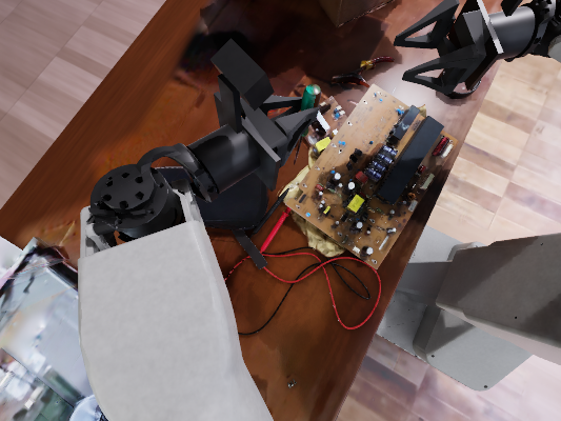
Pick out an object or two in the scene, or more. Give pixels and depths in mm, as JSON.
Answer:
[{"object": "yellow rag", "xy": [315, 241], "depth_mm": 496}, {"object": "green screwdriver", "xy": [311, 94], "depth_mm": 275}, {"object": "large brown circuit board", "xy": [344, 177], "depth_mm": 504}]

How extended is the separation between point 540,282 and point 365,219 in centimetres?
28.2

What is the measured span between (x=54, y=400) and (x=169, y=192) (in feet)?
1.729

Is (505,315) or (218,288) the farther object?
(505,315)

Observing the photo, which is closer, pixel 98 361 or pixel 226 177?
pixel 98 361

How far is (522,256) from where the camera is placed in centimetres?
44.0

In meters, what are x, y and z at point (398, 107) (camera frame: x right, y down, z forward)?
(0.257, -0.224, 0.530)

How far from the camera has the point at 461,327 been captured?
78.6 cm

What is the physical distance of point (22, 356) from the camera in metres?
0.482

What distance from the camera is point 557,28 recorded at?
1.008ft

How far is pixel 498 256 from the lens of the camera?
1.632 feet

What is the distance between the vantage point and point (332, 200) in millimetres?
497

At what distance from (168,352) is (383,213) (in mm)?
441

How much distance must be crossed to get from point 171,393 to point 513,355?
1.029 m

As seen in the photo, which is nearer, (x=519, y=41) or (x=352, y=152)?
(x=519, y=41)

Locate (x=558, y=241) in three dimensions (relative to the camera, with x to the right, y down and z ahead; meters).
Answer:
(0.450, 0.050, 0.388)

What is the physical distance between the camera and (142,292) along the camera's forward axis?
0.570ft

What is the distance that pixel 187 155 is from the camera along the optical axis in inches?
8.69
